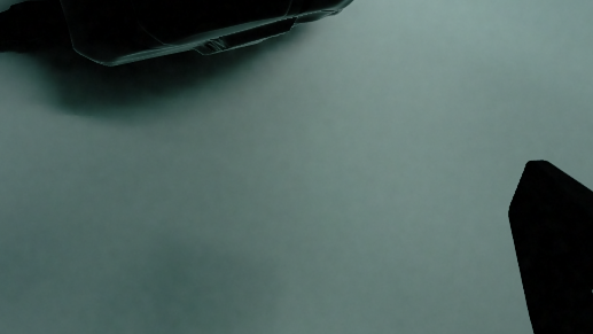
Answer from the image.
Prompt: gripper has to go right for the spot at pixel (x=63, y=26)?
Response: no

Prompt: With a tolerance of 1.2 centimetres, is the gripper pointed at the spot at pixel (x=350, y=0)?
Response: no

Prompt: gripper pushed 10 centimetres where it points... still short of the spot at pixel (x=350, y=0)?
Response: no

Prompt: How far must the jaws travel forward to reach the level of the spot at pixel (x=63, y=26), in cm? Digits only.
Response: 9.5

